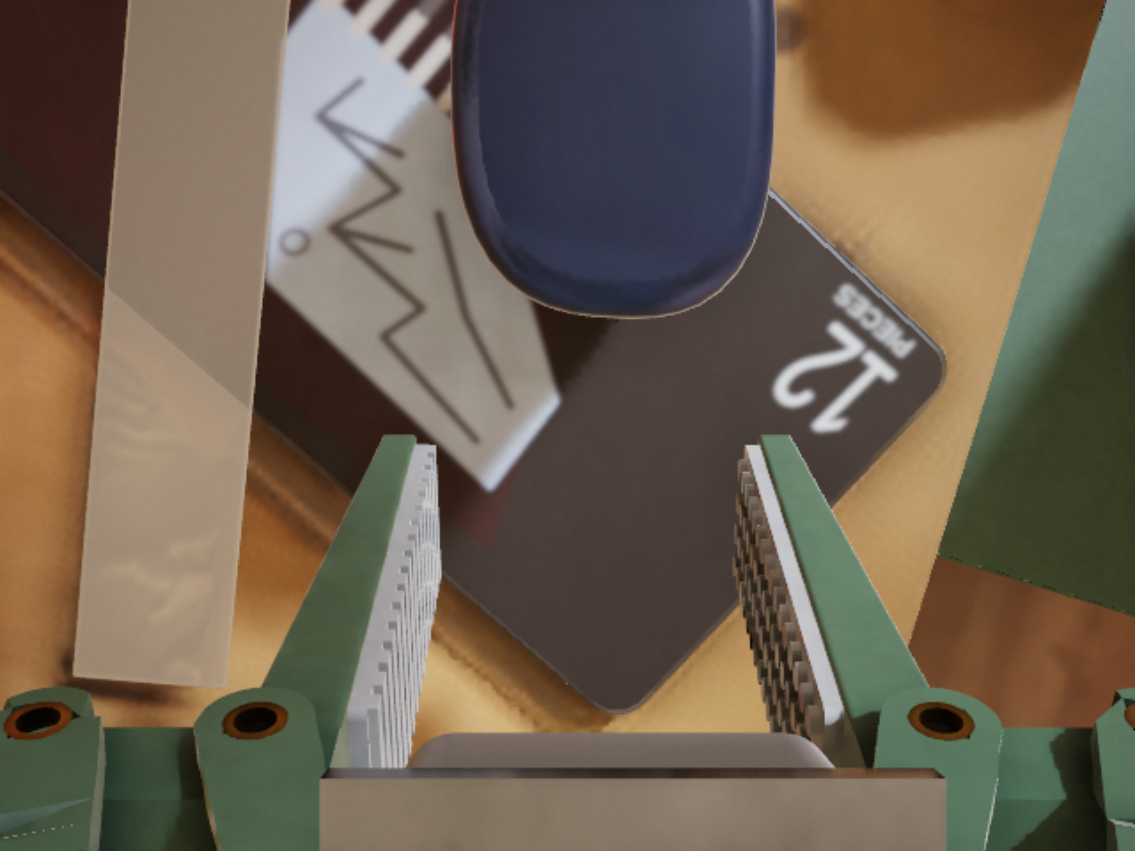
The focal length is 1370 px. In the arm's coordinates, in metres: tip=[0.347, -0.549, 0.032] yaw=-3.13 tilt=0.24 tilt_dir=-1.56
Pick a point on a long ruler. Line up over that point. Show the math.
Long ruler: at (187, 346)
Where the gripper would land: (581, 436)
Gap right in the picture ≈ -0.076 m
Gap up in the picture ≈ 0.017 m
Picture right, in the arm's axes = (cos(yaw), sin(yaw)) = (cos(-3.13), sin(-3.13)) = (-1.000, -0.012)
Picture up, in the arm's axes = (-sin(yaw), cos(yaw)) = (0.012, -1.000)
Move = gap right * picture right + gap up * picture up = -0.076 * (-1.000, -0.012) + 0.017 * (0.012, -1.000) = (0.076, -0.016) m
Goal = tip + move = (0.347, -0.549) + (0.076, -0.016) = (0.423, -0.565) m
Length of the move = sqrt(0.076^2 + (-0.016)^2) = 0.078 m
Lined up before moving (within 0.02 m)? 0.078 >= 0.02, so no
